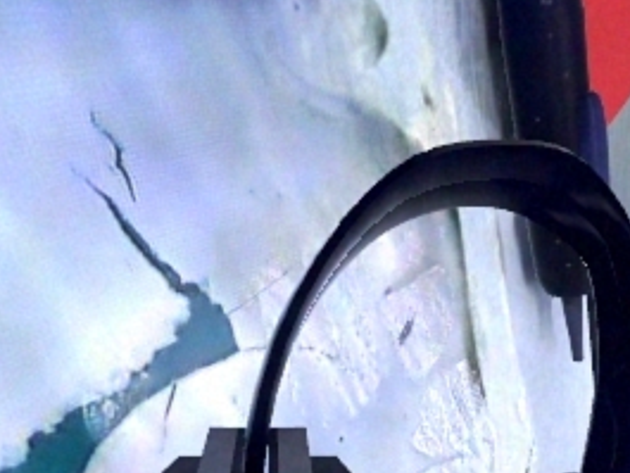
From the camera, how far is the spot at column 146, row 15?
Around 15 cm
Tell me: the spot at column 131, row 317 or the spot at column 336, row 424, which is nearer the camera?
The spot at column 131, row 317
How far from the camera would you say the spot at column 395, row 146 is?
Around 22 cm
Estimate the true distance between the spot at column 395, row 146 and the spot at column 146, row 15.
Around 10 cm
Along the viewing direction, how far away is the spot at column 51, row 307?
Around 14 cm
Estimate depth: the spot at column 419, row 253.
Around 24 cm
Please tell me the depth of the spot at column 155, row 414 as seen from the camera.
Around 16 cm
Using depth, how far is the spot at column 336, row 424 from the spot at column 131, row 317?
Around 10 cm
